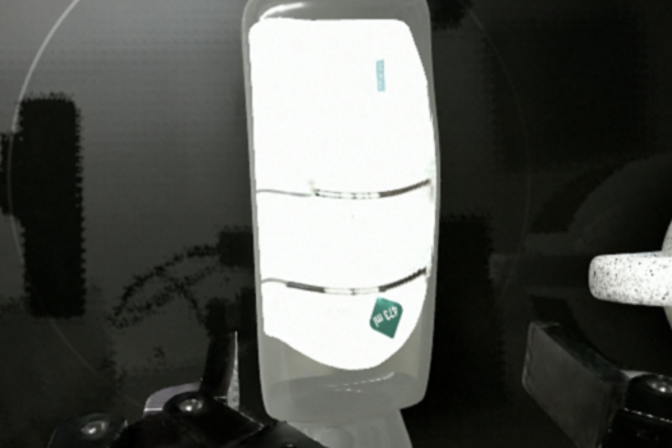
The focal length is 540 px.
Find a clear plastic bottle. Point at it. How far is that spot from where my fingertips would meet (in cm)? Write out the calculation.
Where the fingertips would meet: pixel (373, 339), depth ≈ 17.4 cm
Clear plastic bottle: pixel (356, 94), depth ≈ 18.9 cm
Forward = object depth − fingertip depth = 18.9 − 17.4 = 1.5 cm
Right of the fingertips ≈ -0.3 cm
Down from the fingertips ≈ -8.4 cm
Distance = √(forward² + right² + down²) = √(1.5² + (-0.3)² + (-8.4)²) = 8.5 cm
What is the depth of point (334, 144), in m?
0.189
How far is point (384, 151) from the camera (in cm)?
19.2
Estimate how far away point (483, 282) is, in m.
0.247
